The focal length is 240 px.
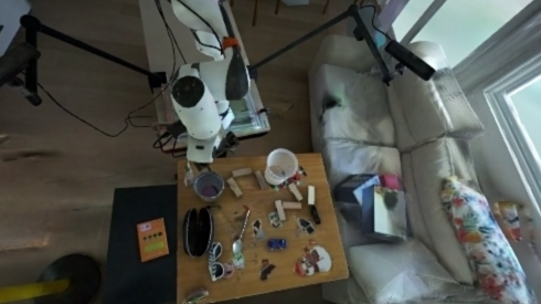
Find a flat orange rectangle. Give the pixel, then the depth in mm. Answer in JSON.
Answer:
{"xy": [151, 250], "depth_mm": 1263}

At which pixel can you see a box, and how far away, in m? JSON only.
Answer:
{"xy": [386, 212], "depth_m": 1.538}

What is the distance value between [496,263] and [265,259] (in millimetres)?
1287

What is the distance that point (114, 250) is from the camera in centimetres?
123.8

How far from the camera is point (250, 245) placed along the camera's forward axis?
87.5 centimetres

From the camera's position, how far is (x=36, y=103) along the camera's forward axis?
25.59 inches

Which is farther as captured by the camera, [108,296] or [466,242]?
[466,242]

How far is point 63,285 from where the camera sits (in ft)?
4.455

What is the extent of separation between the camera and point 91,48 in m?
0.892

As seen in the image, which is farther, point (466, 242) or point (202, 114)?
point (466, 242)

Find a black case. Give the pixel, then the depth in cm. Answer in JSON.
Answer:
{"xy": [200, 243], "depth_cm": 84.0}

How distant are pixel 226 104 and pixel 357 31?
0.626 meters

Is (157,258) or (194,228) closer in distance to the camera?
(194,228)

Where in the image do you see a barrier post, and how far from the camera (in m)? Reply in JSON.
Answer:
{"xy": [73, 271], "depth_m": 1.447}

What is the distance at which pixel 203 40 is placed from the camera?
88.2cm

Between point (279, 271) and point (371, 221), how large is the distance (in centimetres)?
89.1

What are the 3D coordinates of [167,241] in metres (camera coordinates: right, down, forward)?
(-0.558, 0.483, 1.302)

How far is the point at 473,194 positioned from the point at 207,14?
1745 millimetres

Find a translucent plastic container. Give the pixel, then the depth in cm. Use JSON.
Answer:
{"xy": [275, 163], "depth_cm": 100.3}

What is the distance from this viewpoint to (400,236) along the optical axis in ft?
4.902

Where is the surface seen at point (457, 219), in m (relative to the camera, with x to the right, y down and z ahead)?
(1.117, 0.403, 1.463)

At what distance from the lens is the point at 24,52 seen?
1.832 feet

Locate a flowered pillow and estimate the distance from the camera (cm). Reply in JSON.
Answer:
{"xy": [475, 229], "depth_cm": 139.1}
